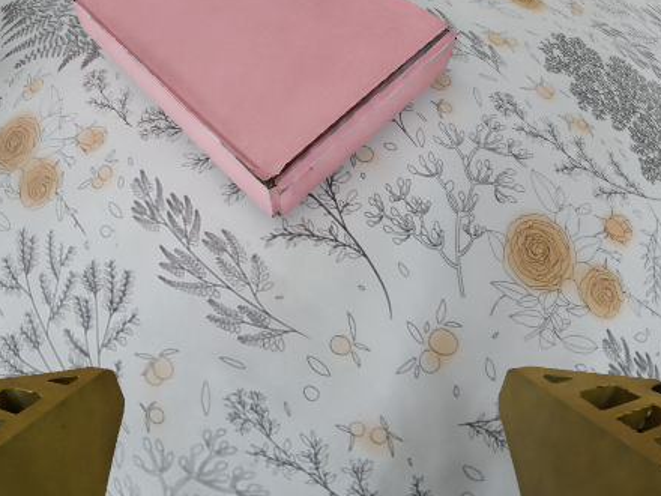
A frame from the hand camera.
the pink box located at (259, 57) distance from viewpoint (cm) = 17.8
pixel (561, 379) distance from viewpoint (cm) = 8.1
pixel (259, 358) distance from viewpoint (cm) = 16.3
pixel (265, 486) distance from viewpoint (cm) = 14.6
pixel (613, 370) distance from viewpoint (cm) = 16.3
